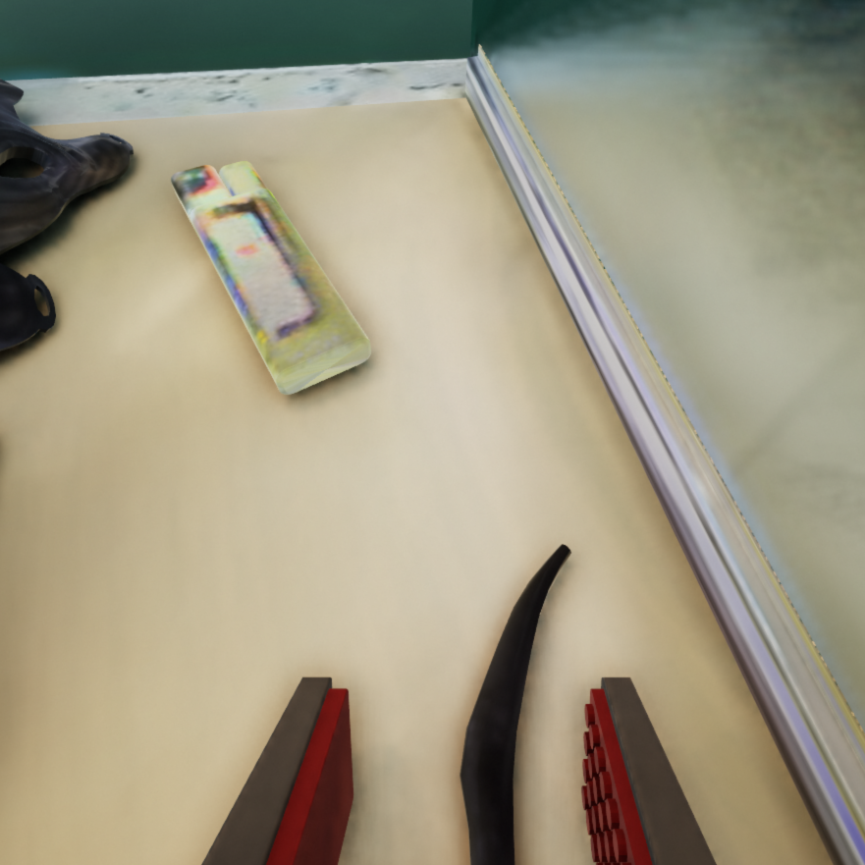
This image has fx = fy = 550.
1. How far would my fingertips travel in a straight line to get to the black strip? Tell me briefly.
roughly 1.2 cm
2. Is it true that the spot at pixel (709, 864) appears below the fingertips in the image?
Yes.
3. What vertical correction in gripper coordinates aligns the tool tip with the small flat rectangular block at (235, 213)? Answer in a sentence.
The up/down offset of the small flat rectangular block at (235, 213) from the tool axis, in the tool frame, is 9.1 cm up.
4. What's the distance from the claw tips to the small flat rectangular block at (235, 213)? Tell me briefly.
Around 15.0 cm to the small flat rectangular block.
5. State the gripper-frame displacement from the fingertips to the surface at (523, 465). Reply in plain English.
Approximately 1.3 cm to the right, 2.7 cm up and 5.5 cm forward.
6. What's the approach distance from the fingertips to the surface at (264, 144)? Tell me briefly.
Around 14.1 cm forward.
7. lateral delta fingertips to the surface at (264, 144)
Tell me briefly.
Maybe 7.9 cm to the left.
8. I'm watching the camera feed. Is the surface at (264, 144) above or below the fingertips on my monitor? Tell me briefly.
In the picture, the surface at (264, 144) is above the fingertips.
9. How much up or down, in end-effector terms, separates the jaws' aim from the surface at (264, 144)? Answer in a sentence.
You need 11.9 cm up.
